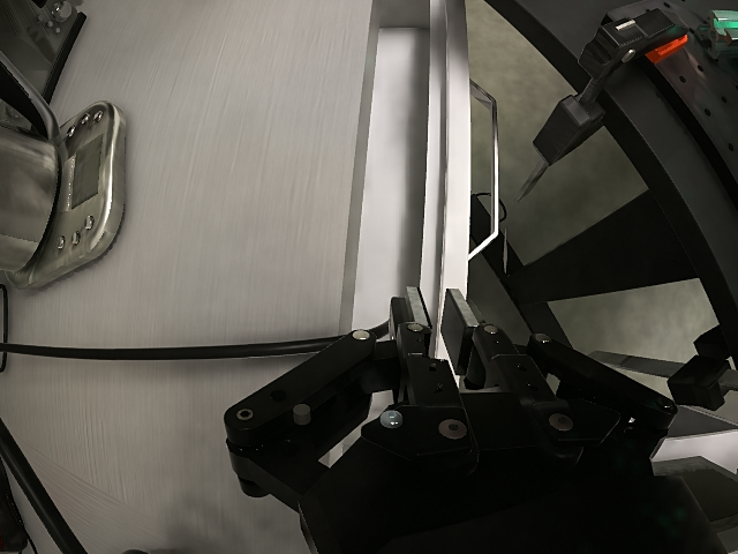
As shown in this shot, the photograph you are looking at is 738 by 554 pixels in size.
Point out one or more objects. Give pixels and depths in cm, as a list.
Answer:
- black cable (226, 350): 20.8 cm

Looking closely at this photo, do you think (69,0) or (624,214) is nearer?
(624,214)

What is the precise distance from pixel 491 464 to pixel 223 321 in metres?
0.216

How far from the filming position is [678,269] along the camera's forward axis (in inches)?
10.16

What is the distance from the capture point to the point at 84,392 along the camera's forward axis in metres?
0.264

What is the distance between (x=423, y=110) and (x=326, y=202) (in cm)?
26.9

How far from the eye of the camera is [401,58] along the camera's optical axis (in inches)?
17.63

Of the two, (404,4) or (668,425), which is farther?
(404,4)

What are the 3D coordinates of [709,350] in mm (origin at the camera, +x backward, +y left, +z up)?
(-198, -257, -55)

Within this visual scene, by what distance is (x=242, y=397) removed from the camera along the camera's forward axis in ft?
0.776

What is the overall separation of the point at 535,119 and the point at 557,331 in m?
0.709

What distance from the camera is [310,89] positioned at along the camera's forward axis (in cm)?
25.2

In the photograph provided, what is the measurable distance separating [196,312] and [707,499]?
2.291 ft

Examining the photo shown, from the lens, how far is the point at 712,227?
15.1 centimetres

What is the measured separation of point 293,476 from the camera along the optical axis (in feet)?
0.241

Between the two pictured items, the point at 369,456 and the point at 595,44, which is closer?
the point at 369,456

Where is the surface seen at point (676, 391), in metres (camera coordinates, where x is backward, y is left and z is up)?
(-0.193, -0.215, -0.080)

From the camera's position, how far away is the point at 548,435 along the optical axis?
0.069 meters
